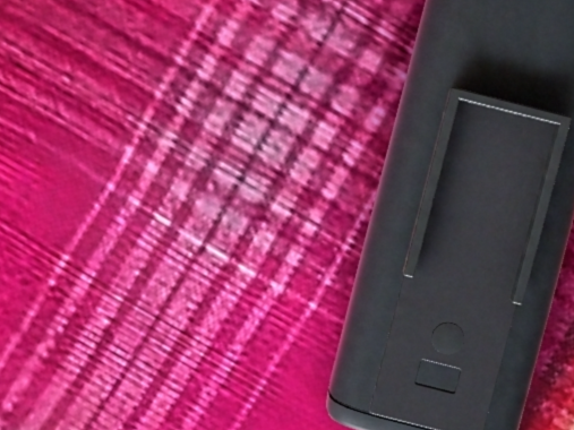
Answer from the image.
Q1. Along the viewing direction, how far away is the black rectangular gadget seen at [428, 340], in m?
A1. 0.144 metres.

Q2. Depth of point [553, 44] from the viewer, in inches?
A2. 5.5 inches.

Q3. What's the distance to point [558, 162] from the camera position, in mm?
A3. 139 millimetres.

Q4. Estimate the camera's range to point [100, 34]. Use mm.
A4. 165 millimetres.

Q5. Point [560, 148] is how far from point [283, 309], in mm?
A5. 49 millimetres.

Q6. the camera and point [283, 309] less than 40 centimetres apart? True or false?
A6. True.

